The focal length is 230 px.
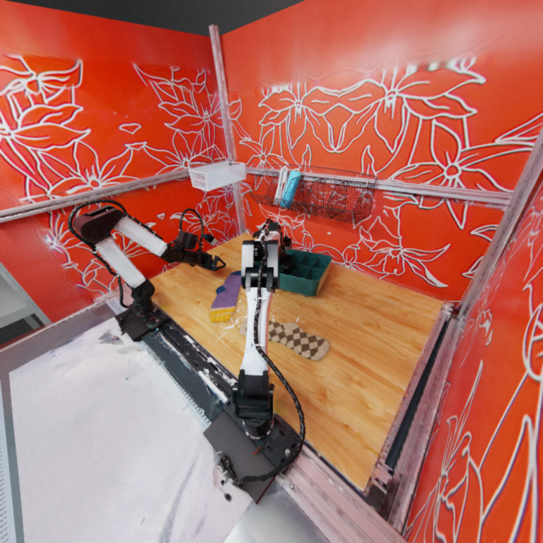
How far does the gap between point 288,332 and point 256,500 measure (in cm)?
42.5

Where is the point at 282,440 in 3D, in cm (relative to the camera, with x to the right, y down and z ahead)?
(2.5, 37.7, 51.8)

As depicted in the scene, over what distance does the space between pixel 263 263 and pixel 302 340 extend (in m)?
0.34

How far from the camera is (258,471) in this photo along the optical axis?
48.3 cm

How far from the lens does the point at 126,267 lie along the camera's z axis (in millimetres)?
772

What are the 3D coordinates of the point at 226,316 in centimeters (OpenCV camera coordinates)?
(-17.0, 17.0, 87.6)

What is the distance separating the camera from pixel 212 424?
1.844 feet

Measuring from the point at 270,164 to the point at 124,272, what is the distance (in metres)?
0.79

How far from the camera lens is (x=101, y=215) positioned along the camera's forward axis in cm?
65.4

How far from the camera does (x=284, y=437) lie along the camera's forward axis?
52.2 cm

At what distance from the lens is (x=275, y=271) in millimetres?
561

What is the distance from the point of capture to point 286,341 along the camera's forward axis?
2.503ft

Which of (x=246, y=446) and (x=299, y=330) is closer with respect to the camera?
(x=246, y=446)

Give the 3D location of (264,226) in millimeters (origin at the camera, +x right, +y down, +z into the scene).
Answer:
(-28, -170, 878)

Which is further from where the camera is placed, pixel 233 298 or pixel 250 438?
pixel 233 298

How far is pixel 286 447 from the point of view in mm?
505

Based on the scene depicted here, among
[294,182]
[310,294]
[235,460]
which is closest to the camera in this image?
[235,460]

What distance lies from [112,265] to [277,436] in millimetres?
689

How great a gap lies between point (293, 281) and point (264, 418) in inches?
20.19

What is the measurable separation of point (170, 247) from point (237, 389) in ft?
1.89

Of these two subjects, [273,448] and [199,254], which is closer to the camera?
[273,448]

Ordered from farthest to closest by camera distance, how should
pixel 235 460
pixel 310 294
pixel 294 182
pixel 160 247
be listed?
pixel 294 182 → pixel 310 294 → pixel 160 247 → pixel 235 460

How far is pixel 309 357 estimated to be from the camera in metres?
0.71
